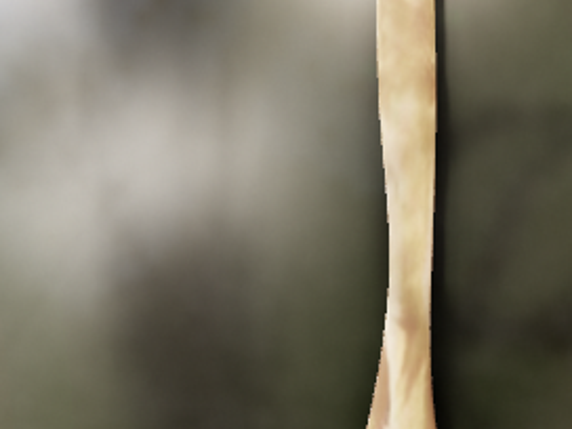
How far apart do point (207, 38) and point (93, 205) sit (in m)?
0.07

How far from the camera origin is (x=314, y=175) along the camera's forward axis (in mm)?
144

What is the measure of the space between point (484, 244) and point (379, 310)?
38 millimetres

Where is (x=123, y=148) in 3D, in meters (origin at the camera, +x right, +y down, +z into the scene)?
(-0.059, -0.023, 0.160)

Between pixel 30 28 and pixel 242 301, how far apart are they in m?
0.14

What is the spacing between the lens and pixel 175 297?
0.16 m

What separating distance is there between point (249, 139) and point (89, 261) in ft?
0.25

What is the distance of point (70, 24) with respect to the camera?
0.541ft

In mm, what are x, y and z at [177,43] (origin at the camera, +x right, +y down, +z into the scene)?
(-40, -58, 153)

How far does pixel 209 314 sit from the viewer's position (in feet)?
0.51

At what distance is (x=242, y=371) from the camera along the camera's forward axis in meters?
0.15

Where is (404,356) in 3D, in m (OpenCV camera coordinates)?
(0.034, 0.042, 0.130)

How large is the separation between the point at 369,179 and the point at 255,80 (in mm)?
49

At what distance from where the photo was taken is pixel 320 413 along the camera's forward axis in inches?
5.83

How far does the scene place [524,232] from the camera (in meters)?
0.13

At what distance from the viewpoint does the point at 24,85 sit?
171 millimetres

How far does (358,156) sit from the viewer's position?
14.0 centimetres
